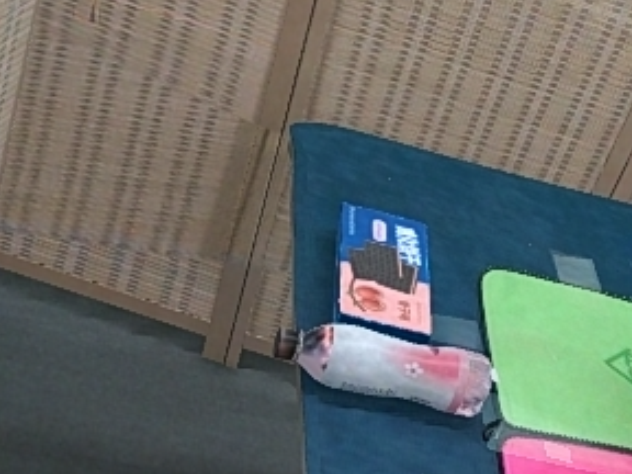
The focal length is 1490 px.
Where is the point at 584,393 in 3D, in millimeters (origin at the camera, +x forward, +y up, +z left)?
(1582, -169, -289)

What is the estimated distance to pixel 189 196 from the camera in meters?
2.45

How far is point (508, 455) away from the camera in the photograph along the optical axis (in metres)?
1.46

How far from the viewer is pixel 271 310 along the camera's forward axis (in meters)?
2.55

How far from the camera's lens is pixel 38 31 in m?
2.34

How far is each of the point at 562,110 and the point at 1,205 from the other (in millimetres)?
934

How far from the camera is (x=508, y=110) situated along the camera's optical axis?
229.5 cm

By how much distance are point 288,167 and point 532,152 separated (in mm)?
386

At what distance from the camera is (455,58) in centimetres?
225.3

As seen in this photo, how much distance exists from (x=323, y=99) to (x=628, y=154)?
1.589 feet

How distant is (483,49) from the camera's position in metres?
2.24

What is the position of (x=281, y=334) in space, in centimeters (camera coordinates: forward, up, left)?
(143.7, -9.4, 3.2)

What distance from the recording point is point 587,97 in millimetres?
2272
